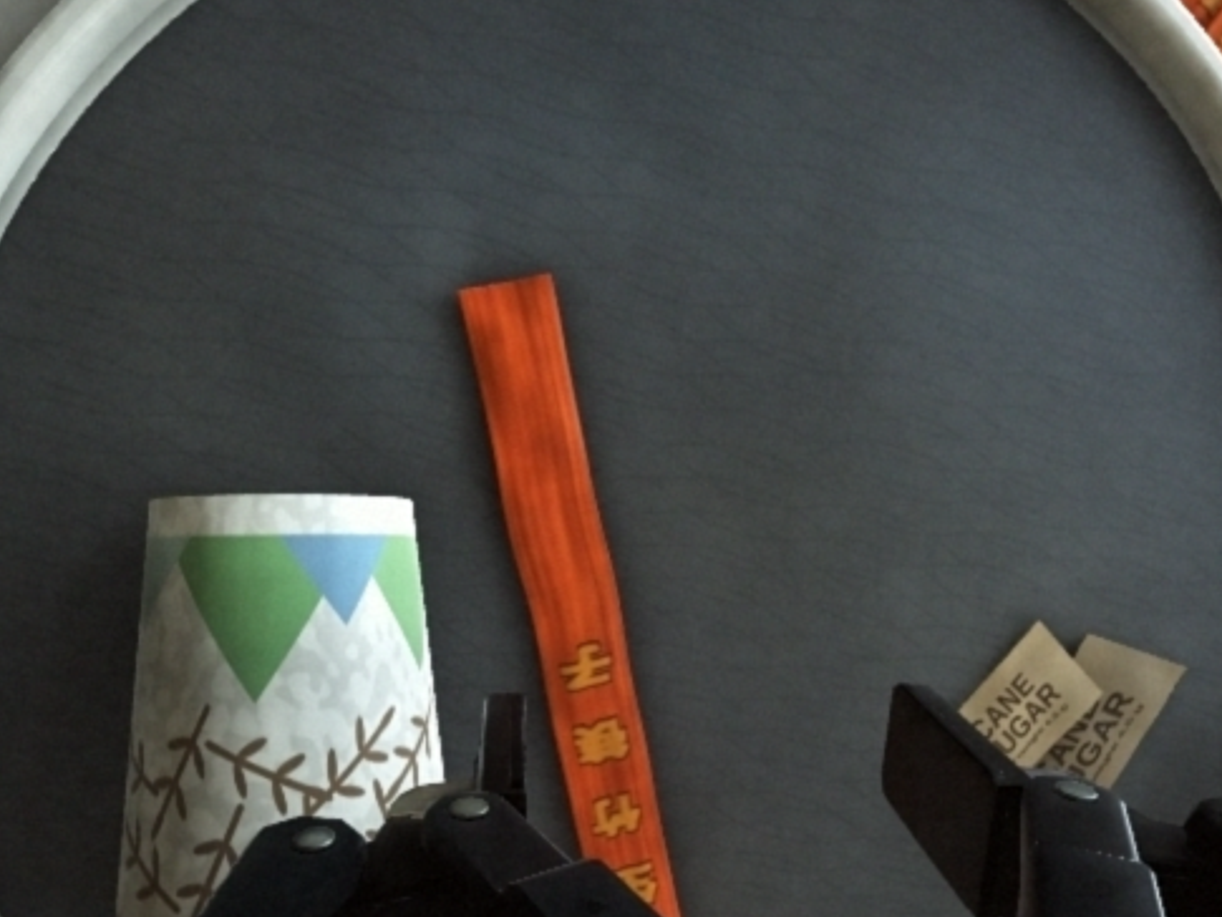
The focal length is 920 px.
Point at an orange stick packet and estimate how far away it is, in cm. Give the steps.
Position in the image: (568, 565)
Opposite edges: (532, 621), (619, 603)
Span in pixels = √((619 - 532)² + (621 - 603)²) = 89 px
Real span ≈ 2.6 cm
Depth = focal length · real span / span in pixels = 920 · 2.6 / 89 = 26.9 cm
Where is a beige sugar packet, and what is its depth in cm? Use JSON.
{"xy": [1089, 739], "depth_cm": 30.8}
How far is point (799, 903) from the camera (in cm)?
30.1
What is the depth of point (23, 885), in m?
0.254
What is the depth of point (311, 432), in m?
0.252
